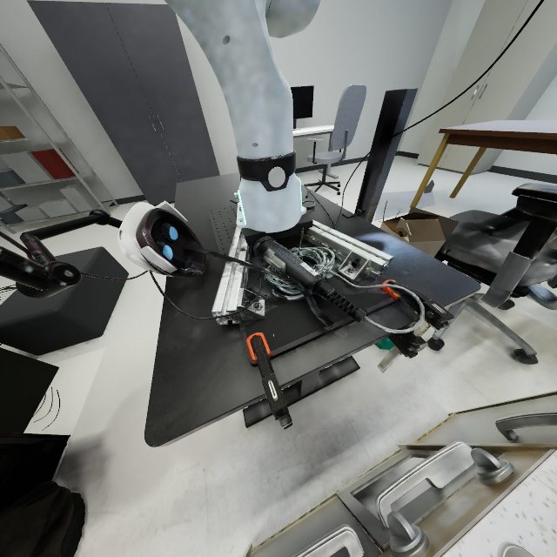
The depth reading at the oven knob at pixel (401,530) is 10 in.
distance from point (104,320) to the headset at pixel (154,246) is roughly 53 in
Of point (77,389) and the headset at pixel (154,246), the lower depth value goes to the headset at pixel (154,246).
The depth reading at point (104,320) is 45 in.
